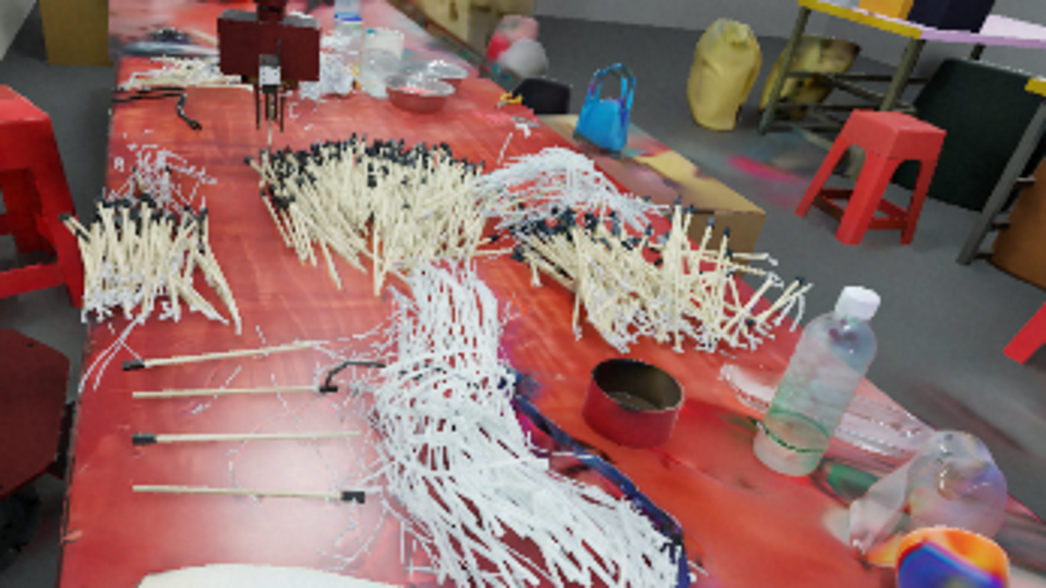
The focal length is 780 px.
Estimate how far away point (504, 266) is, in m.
1.134
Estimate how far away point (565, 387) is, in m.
0.890
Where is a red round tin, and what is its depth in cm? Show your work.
Location: (625, 417)
Endpoints: (588, 389), (678, 419)
Size in pixels = sqrt((678 - 588)^2 + (419 - 389)^2) = 95 px
Actual size ≈ 9.7 cm
Depth = focal length * actual size / size in pixels = 780 * 9.7 / 95 = 79.6 cm
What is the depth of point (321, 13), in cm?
250.6
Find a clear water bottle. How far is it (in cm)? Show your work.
Location: (803, 384)
Endpoints: (776, 469), (853, 316)
Size in pixels = sqrt((853 - 776)^2 + (469 - 316)^2) = 171 px
Actual size ≈ 17.1 cm
Depth = focal length * actual size / size in pixels = 780 * 17.1 / 171 = 78.0 cm
